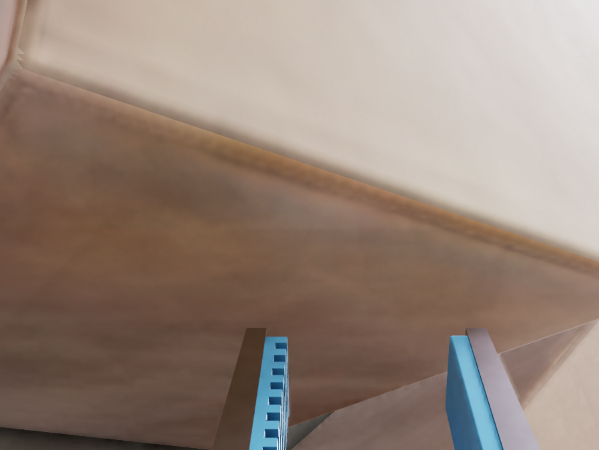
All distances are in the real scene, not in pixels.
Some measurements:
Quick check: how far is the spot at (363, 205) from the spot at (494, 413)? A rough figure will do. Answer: 4 cm
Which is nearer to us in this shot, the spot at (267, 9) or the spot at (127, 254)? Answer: the spot at (267, 9)
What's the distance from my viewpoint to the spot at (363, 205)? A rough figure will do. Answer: 13 cm
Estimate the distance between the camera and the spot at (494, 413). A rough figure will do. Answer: 12 cm
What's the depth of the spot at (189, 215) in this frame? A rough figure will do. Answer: 13 cm
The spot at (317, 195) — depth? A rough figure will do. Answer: 13 cm
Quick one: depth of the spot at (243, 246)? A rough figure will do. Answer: 14 cm
